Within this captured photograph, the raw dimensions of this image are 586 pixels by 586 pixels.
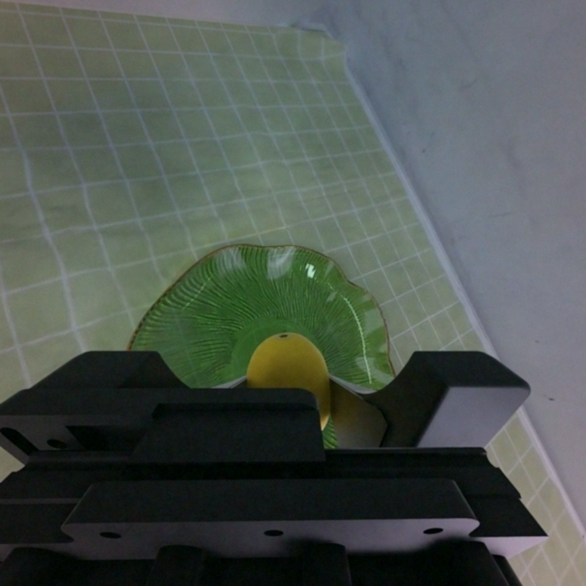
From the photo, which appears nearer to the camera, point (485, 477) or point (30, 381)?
point (485, 477)

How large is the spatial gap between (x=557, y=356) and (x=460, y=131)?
29.6 centimetres

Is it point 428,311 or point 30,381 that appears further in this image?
point 428,311

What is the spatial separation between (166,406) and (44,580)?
2.2cm

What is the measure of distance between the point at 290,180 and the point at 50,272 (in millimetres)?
259

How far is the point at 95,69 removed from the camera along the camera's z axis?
0.202 meters

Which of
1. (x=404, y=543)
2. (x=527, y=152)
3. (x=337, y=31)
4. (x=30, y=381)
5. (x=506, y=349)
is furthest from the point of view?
(x=337, y=31)

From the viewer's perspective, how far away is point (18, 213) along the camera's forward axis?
0.530 feet

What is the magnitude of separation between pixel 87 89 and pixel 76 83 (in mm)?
10

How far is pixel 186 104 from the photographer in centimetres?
22.1

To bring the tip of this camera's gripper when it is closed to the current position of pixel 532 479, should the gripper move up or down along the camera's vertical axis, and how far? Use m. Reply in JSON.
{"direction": "down", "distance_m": 0.183}

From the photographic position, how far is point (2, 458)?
13.3 cm

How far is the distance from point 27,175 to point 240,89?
0.253 meters

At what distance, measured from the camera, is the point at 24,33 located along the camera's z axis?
190 mm

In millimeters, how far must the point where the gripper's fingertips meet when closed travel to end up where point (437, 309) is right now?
241

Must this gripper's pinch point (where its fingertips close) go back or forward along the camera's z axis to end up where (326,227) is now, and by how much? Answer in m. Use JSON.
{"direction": "forward", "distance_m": 0.090}

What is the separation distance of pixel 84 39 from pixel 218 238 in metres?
0.273

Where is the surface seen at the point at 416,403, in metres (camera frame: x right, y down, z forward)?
(0.032, 0.028, 0.046)

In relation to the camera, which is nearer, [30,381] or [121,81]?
[30,381]

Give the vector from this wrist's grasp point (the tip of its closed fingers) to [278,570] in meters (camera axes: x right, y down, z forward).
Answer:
(0.002, -0.029, -0.122)

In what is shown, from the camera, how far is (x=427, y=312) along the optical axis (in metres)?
0.253

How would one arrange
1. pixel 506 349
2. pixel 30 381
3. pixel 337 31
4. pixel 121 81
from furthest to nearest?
1. pixel 337 31
2. pixel 506 349
3. pixel 121 81
4. pixel 30 381

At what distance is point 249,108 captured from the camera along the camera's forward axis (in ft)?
0.794

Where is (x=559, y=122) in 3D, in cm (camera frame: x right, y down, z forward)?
(24.2, -15.4, 16.5)

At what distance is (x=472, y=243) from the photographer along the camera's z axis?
0.821ft

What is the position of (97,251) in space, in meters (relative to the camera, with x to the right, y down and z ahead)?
(-0.184, -0.039, 0.171)

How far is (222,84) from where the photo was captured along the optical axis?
238 millimetres
